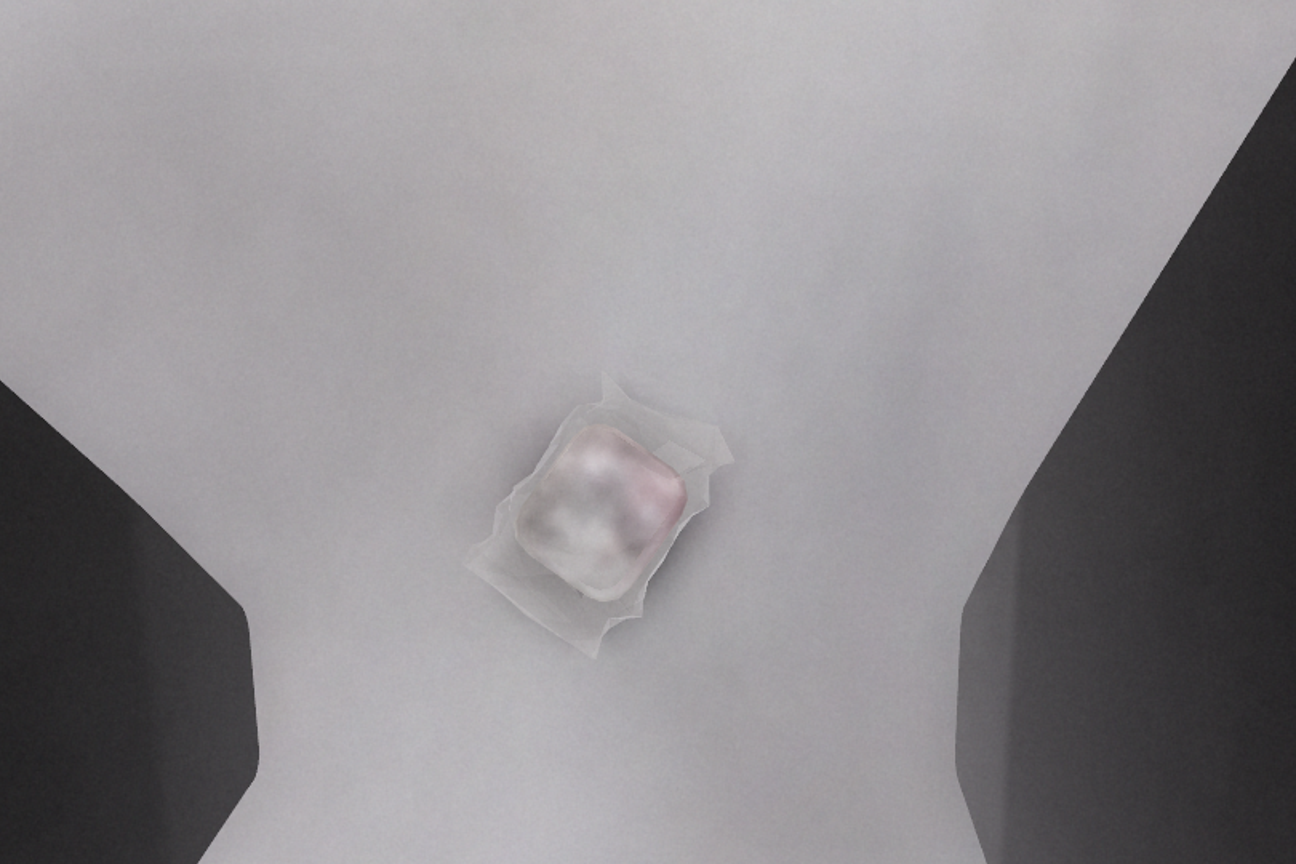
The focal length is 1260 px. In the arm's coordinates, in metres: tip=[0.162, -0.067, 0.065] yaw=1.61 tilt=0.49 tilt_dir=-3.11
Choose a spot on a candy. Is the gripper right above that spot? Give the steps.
Candy: pixel (580, 519)
Spot straight below the gripper: (645, 695)
Offset right in the image ~ -0.006 m
Offset up in the image ~ 0.017 m
Image right, in the arm's axes = (cos(yaw), sin(yaw)) = (cos(1.61), sin(1.61)) = (-0.039, 0.999)
Image up, in the arm's axes = (-sin(yaw), cos(yaw)) = (-0.999, -0.039)
Move = offset right * image right + offset up * image up = -0.006 * (-0.039, 0.999) + 0.017 * (-0.999, -0.039) = (-0.017, -0.007) m
New position = tip + move = (0.162, -0.067) + (-0.017, -0.007) = (0.145, -0.074) m
Distance to move = sqrt((-0.017)**2 + (-0.007)**2) = 0.018 m
Lined up (within 0.02 m)? 0.018 < 0.02, so yes
